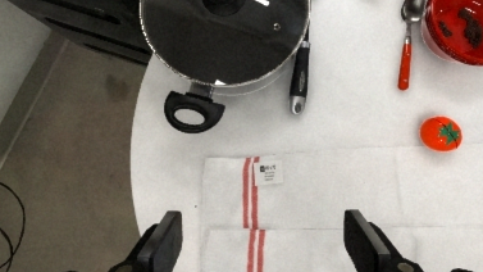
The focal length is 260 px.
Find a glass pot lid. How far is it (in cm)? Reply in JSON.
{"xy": [255, 17], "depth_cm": 36.1}
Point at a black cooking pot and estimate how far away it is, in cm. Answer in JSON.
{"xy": [200, 105], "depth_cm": 35.8}
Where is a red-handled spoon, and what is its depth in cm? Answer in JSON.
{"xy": [414, 5], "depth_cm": 50.3}
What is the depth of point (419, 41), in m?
0.499
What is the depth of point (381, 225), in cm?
43.5
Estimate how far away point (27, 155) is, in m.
1.149
